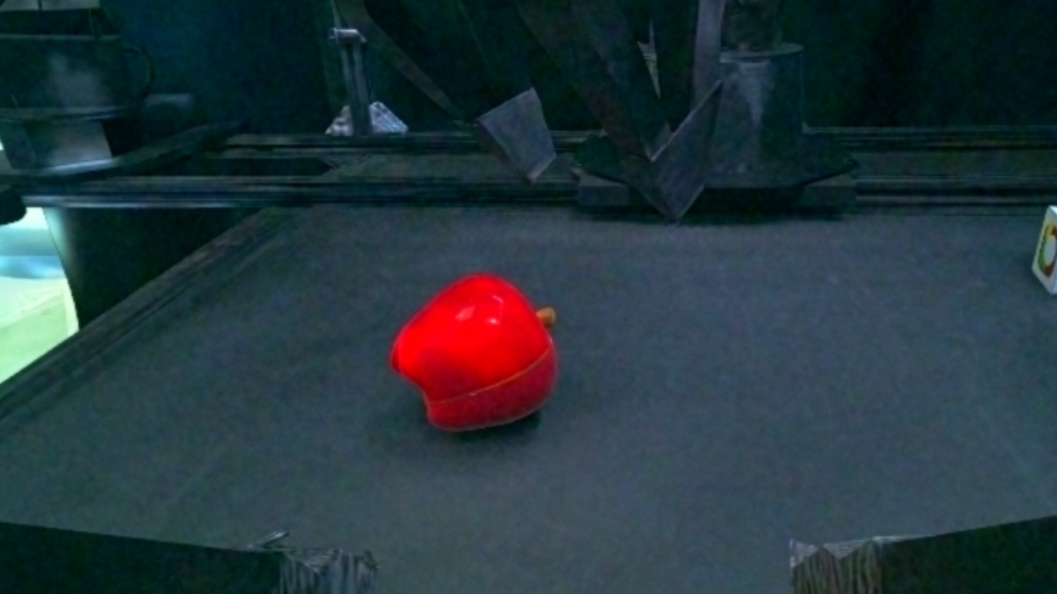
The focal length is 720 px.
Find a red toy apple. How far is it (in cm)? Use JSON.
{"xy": [488, 333], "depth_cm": 24.6}
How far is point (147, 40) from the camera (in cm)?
74.7
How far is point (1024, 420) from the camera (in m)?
0.273
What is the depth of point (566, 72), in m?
0.162
